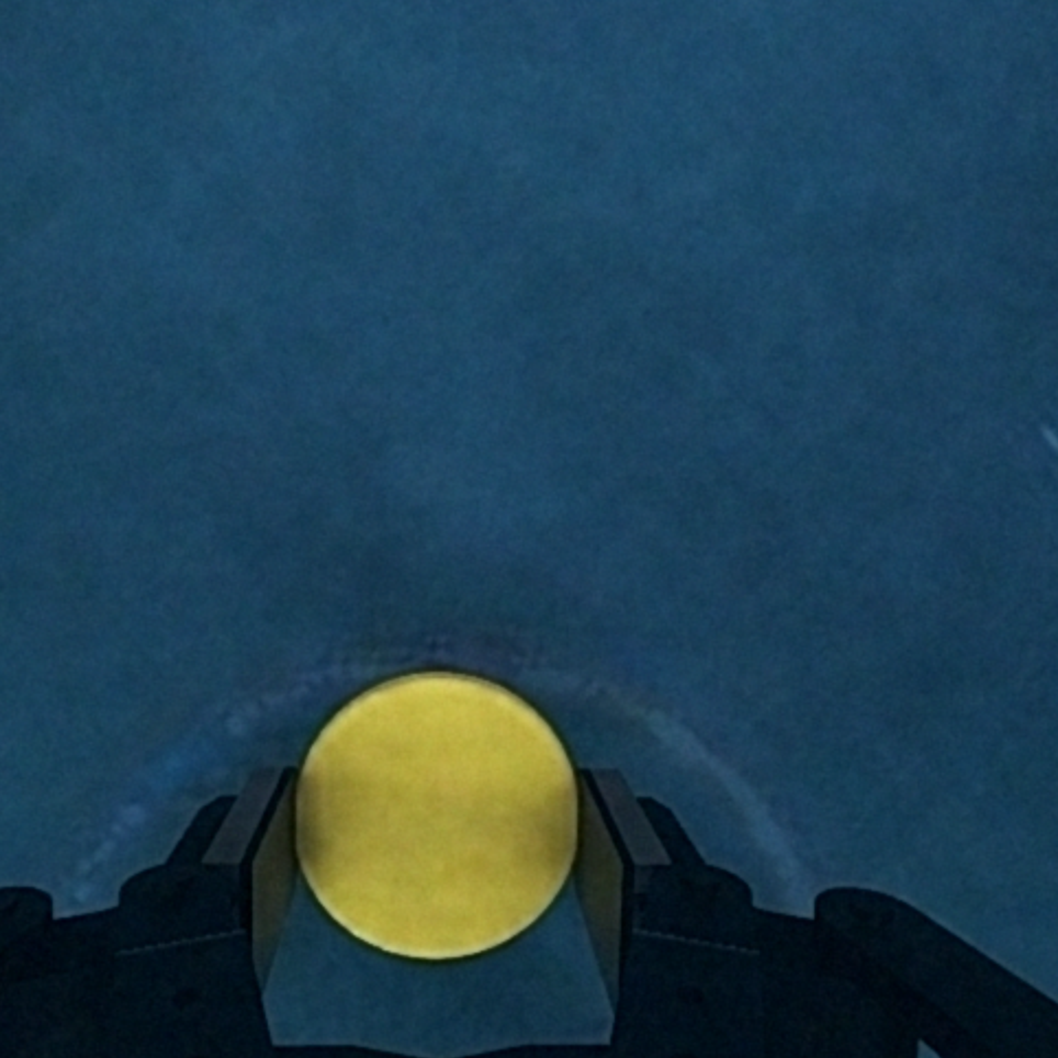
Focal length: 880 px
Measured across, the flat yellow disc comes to 4.7 centimeters.
